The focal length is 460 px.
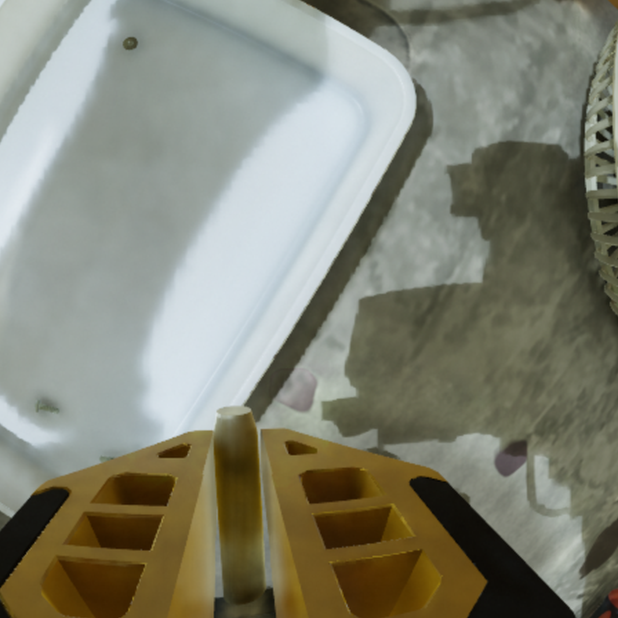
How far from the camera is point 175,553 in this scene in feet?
0.157

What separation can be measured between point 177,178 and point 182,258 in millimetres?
34

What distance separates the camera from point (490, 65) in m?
0.197

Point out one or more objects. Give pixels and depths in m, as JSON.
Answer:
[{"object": "white plastic tray", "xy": [180, 208], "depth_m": 0.185}]

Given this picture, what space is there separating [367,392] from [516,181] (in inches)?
4.92

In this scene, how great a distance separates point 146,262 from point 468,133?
159mm

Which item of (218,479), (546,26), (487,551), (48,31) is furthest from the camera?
(546,26)

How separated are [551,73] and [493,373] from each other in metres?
0.159

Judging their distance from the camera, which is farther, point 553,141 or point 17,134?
point 553,141

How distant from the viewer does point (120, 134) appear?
176 mm

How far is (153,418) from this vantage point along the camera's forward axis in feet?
0.648

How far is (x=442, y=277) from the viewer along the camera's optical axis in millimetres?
209

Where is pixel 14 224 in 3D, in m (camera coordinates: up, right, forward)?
(0.037, -0.131, 0.174)

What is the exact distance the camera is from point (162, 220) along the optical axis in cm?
18.5

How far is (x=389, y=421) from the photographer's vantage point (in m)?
0.217

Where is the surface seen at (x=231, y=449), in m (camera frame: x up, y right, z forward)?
(-0.026, -0.014, 0.083)

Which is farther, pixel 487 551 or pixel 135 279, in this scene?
pixel 135 279

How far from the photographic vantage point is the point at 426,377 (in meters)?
0.216
